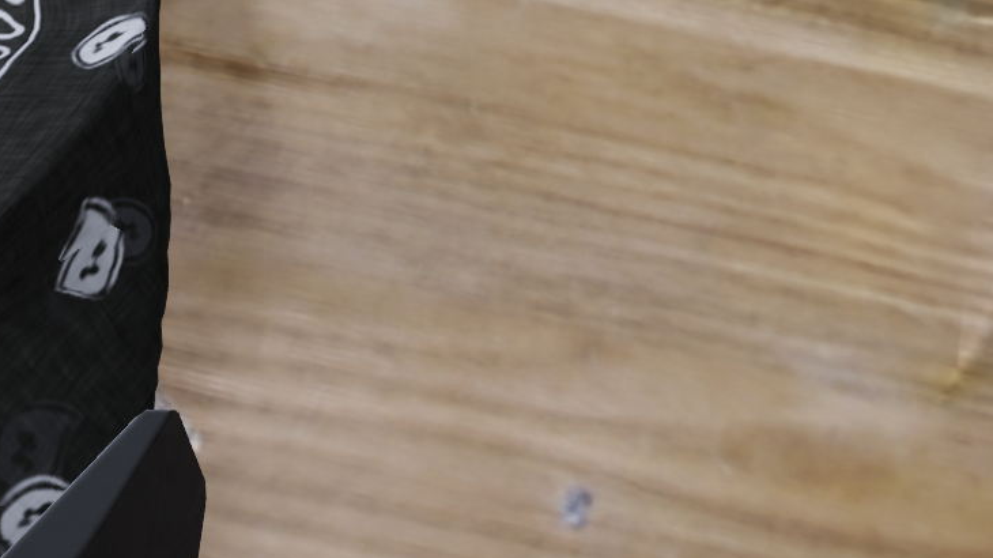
Which direction, left or right, aligns the end effector with the point at (782, 212)?
right
Distance the end effector must still advance to come level with the point at (782, 212)? Write numbers in words.
one hundred thirty-two millimetres
